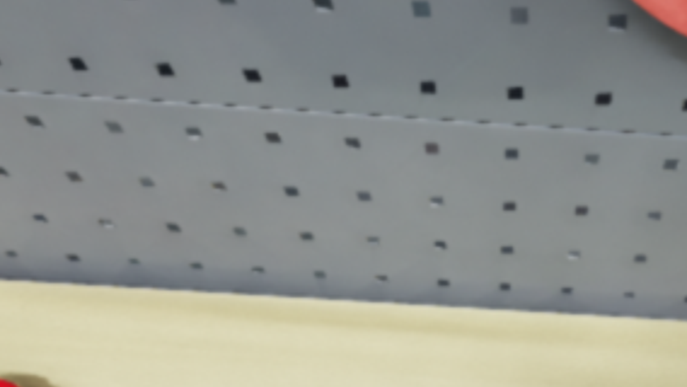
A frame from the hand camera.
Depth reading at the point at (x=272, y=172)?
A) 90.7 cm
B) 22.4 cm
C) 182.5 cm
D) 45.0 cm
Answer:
B
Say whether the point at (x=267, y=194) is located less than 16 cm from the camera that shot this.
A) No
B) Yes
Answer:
A
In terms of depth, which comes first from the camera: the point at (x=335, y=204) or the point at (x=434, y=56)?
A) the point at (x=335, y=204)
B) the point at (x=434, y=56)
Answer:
B
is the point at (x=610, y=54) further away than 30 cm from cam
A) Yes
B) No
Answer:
B
